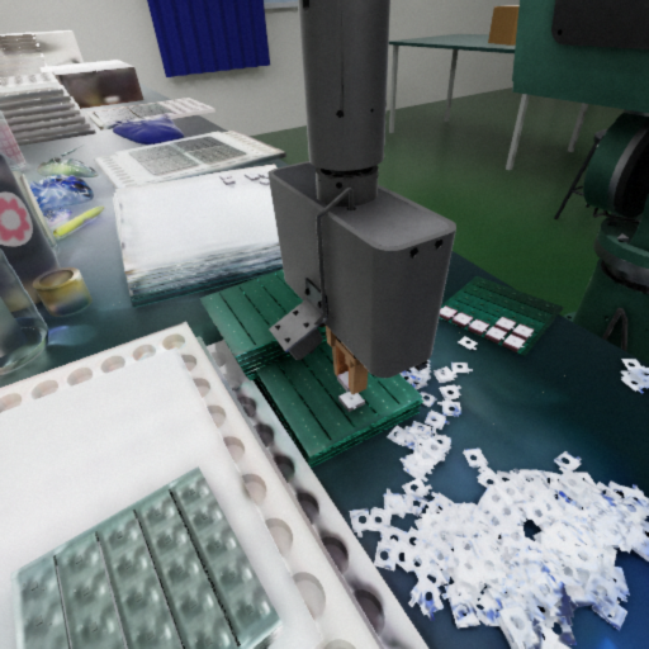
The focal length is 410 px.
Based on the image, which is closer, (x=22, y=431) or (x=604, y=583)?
(x=604, y=583)

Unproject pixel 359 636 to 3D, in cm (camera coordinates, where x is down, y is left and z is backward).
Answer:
(16.5, -1.8, -21.5)

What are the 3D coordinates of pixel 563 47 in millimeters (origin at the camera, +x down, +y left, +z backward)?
(-247, -213, -363)

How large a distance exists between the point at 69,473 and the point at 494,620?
0.304m

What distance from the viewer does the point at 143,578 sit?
9.17 inches

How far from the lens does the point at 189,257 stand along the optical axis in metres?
0.528

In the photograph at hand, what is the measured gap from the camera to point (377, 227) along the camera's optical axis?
0.676 ft

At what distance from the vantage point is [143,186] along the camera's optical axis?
0.717m

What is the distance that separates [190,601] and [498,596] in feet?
0.614

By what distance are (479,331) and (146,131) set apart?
1201mm

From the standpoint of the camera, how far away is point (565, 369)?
0.416 meters

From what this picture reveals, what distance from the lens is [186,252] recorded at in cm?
53.8

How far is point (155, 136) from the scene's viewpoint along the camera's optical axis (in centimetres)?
120.3

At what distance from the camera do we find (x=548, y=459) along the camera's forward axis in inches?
13.27

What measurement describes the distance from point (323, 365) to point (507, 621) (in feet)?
0.770

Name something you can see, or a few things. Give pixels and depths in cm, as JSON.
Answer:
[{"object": "circuit panel", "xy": [160, 524], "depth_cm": 25.7}, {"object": "white tray", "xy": [117, 162], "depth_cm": 101.5}]

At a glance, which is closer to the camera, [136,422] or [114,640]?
[114,640]

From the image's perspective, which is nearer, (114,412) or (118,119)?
(114,412)
